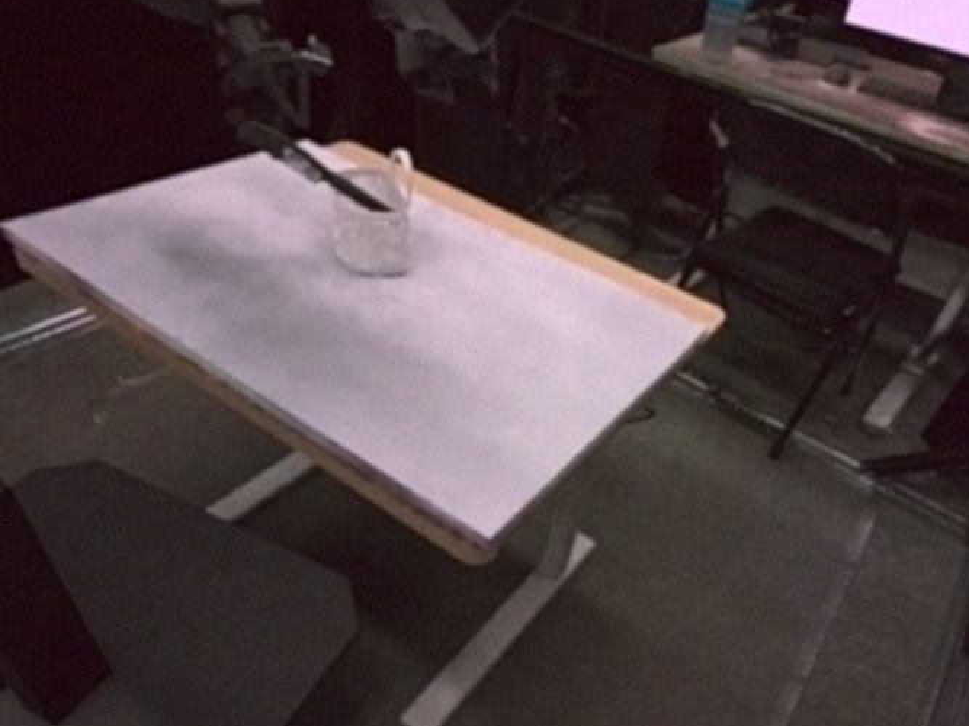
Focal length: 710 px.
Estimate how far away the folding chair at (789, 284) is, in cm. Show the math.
True size ≈ 46.1 cm
Opposite edges: (685, 262), (886, 305)
Apparent size = √((886 − 685)² + (305 − 262)²) = 206 px
Distance from the camera = focal length × true size ÷ apparent size = 710 × 46.1 ÷ 206 = 158.9 cm
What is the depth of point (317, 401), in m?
0.76
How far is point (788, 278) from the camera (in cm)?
160.0
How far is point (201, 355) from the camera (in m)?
0.79
